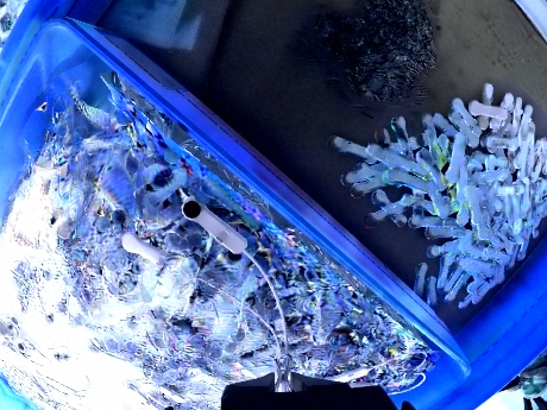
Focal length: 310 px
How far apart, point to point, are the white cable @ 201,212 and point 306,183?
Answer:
~0.100 m.
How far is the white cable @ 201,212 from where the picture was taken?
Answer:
~0.157 m.
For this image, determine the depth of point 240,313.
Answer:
~0.170 m.
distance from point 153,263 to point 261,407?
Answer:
~0.103 m.
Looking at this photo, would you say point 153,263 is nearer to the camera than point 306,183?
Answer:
Yep.
